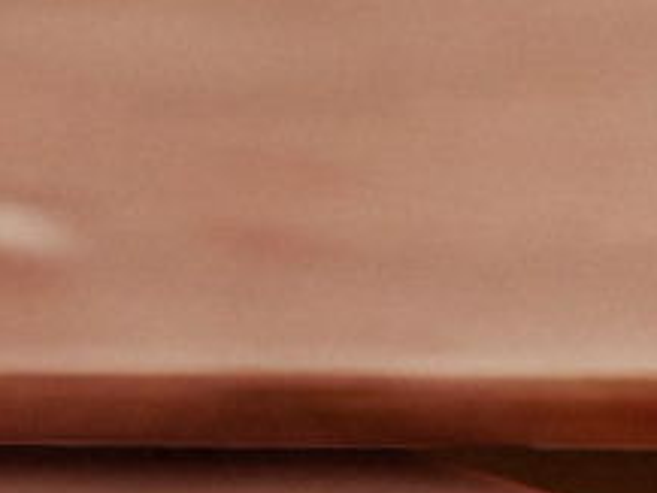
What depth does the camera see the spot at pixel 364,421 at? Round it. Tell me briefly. Roughly 16 inches.
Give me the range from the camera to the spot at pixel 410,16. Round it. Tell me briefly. Estimated at 18 inches.
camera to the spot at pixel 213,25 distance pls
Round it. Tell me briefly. 18 inches from the camera.
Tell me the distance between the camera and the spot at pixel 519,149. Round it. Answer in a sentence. The depth is 17 inches.
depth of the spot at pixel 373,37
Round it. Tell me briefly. Depth: 18 inches.
